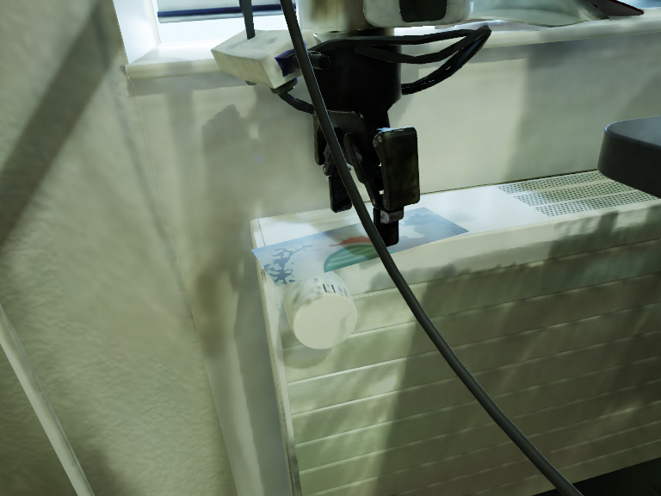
* **lens-to-white knob near [311, 317] distance (cm):** 37.7
* **straight-line distance the white knob near [311, 317] to the printed paper near [353, 238] (cm):** 10.0
* **the printed paper near [353, 238] depth (from camera) (cm):** 44.0
